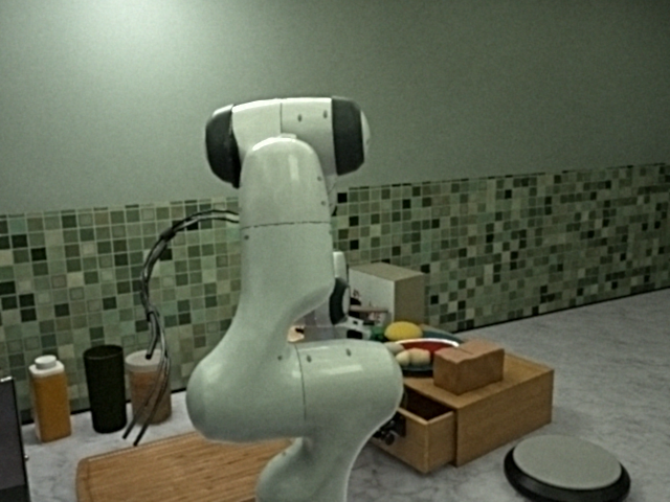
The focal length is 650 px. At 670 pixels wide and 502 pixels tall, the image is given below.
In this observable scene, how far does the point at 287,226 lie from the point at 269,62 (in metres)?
0.981

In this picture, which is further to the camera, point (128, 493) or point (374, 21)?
point (374, 21)

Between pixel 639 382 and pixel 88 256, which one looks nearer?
pixel 88 256

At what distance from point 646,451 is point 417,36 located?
116.7 cm

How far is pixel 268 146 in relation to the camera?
74.7 cm

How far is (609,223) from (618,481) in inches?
51.96

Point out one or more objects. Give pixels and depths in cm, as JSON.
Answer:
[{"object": "orange bottle", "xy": [49, 385], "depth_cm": 137.8}, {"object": "dark cup", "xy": [102, 374], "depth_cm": 139.9}, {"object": "small brown box", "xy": [465, 369], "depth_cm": 129.1}]

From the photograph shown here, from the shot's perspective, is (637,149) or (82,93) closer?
(82,93)

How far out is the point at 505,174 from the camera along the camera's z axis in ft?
6.617

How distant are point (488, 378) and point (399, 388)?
2.056 feet

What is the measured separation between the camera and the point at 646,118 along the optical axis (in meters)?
2.272

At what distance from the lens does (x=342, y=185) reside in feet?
5.768

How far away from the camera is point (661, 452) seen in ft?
4.319

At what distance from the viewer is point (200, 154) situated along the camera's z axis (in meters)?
1.562

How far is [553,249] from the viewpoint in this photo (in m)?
2.169

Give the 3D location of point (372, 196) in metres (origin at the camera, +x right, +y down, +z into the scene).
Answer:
(0.103, -0.152, 1.805)

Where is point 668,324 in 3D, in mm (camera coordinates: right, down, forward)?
(1062, 235, 2082)

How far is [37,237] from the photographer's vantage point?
1.425 m
